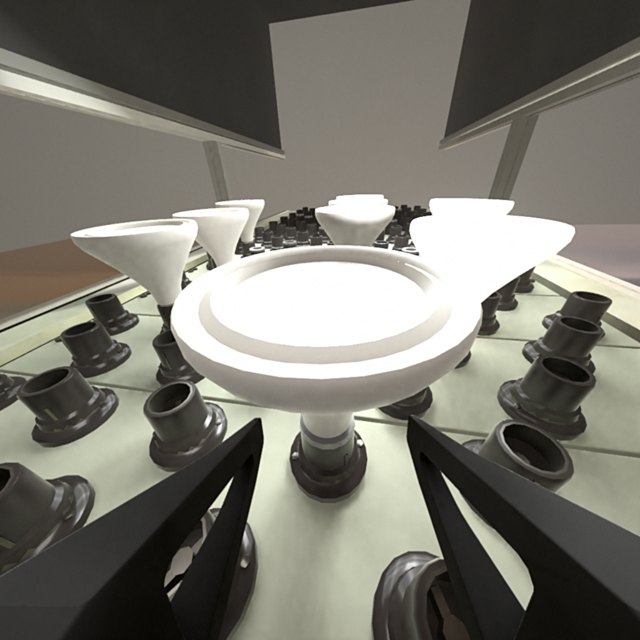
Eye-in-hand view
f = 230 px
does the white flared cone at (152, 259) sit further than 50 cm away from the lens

no

